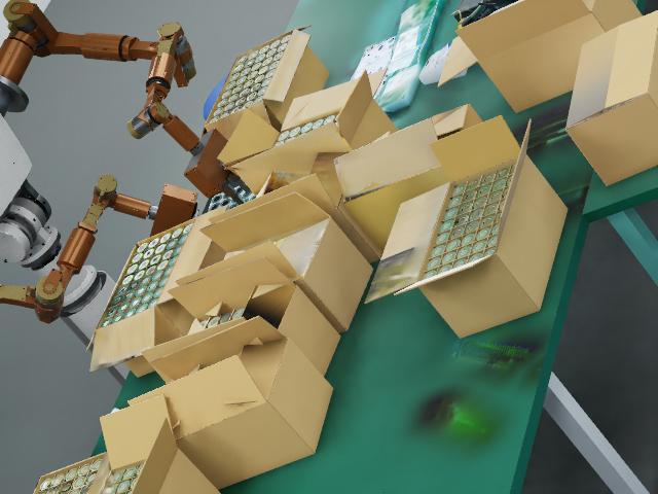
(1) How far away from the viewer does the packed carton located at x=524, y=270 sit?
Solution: About 3.97 m.
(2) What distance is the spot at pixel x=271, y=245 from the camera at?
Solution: About 4.28 m.
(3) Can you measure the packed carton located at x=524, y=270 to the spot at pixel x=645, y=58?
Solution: About 0.49 m.
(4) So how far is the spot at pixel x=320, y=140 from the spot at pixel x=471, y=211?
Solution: About 0.58 m.
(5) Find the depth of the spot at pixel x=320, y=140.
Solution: About 4.56 m.
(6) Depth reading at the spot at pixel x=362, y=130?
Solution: About 4.68 m.
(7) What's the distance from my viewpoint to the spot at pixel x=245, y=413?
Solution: About 4.05 m.
